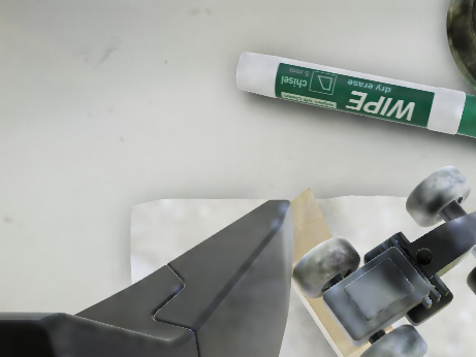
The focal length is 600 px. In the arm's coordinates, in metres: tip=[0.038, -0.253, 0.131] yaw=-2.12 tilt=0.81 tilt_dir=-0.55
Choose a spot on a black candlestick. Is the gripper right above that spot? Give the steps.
Black candlestick: at (466, 42)
Going straight down, the gripper lands at: (378, 318)
Offset right in the picture ≈ 0.039 m
Offset up in the picture ≈ 0.120 m
Picture right, in the arm's axes = (cos(yaw), sin(yaw)) = (cos(-2.12), sin(-2.12)) = (-0.522, -0.853)
Picture up, in the arm's axes = (-sin(yaw), cos(yaw)) = (0.853, -0.522)
Move = offset right × picture right + offset up × picture up = 0.039 × (-0.522, -0.853) + 0.120 × (0.853, -0.522) = (0.082, -0.096) m
New position = tip + move = (0.038, -0.253) + (0.082, -0.096) = (0.120, -0.349) m
Distance to move = √(0.082² + (-0.096)²) = 0.126 m
Lined up (within 0.02 m)? 0.126 ≥ 0.02, so no
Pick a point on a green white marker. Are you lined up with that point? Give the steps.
Green white marker: at (425, 111)
Going straight down, the gripper lands at: (378, 318)
Offset right in the picture ≈ 0.020 m
Offset up in the picture ≈ 0.082 m
Picture right, in the arm's axes = (cos(yaw), sin(yaw)) = (cos(-2.12), sin(-2.12)) = (-0.522, -0.853)
Picture up, in the arm's axes = (-sin(yaw), cos(yaw)) = (0.853, -0.522)
Move = offset right × picture right + offset up × picture up = 0.020 × (-0.522, -0.853) + 0.082 × (0.853, -0.522) = (0.060, -0.060) m
New position = tip + move = (0.038, -0.253) + (0.060, -0.060) = (0.098, -0.313) m
Distance to move = √(0.060² + (-0.060)²) = 0.085 m
Lined up (within 0.02 m)? 0.085 ≥ 0.02, so no
